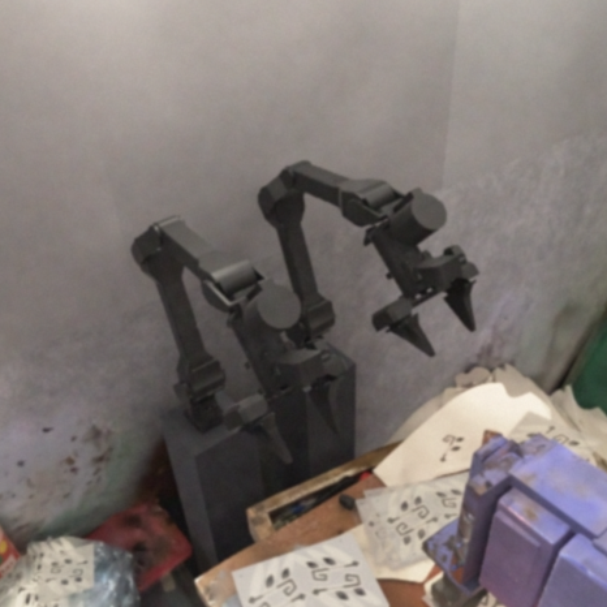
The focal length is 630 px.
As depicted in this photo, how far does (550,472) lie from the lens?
0.741 meters

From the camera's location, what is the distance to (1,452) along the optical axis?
1.205 metres

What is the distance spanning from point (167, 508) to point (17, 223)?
0.861 m

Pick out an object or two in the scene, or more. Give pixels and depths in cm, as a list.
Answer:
- purple-blue press machine (605,585): 64.3 cm
- red folded bag (158,543): 140.7 cm

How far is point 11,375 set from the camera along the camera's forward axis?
1.139 metres

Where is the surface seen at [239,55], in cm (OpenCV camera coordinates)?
(-11.4, -43.0, 111.8)

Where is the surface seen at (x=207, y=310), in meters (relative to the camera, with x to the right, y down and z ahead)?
(-0.206, 0.016, 1.337)

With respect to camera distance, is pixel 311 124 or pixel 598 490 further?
pixel 311 124

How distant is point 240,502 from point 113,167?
726mm

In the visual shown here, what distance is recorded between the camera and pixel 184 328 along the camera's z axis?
3.603ft

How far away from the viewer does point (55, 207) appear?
3.434ft

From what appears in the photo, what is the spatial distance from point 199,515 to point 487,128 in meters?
1.131

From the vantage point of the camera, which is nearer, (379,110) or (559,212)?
(379,110)

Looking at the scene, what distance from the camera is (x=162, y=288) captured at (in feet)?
3.504

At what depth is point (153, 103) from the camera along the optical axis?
106.6 centimetres

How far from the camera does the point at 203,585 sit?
39.54 inches

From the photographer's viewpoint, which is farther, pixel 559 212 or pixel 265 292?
pixel 559 212

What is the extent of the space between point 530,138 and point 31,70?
1.249 meters
